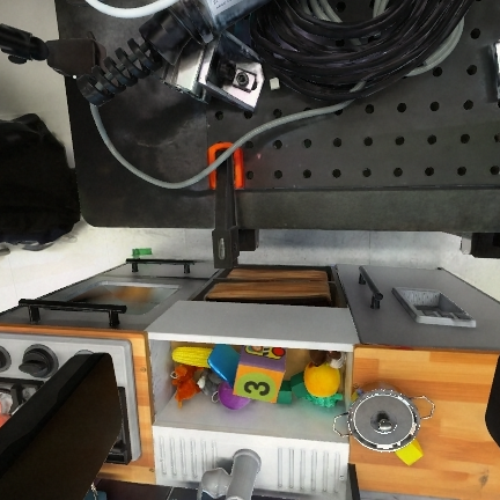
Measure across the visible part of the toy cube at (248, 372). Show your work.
True size ≈ 11.9 cm
Edges: (213, 370), (283, 375)
Size in pixels = √((283 − 213)² + (375 − 370)²) = 70 px
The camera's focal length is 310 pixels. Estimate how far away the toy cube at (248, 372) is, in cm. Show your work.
Depth = focal length × true size / size in pixels = 310 × 11.9 / 70 = 52.7 cm
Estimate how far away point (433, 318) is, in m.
0.542
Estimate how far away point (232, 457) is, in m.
0.513
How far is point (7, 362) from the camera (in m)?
0.506
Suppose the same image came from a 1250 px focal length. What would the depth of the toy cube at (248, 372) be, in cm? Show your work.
Depth = focal length × true size / size in pixels = 1250 × 11.9 / 70 = 212.5 cm
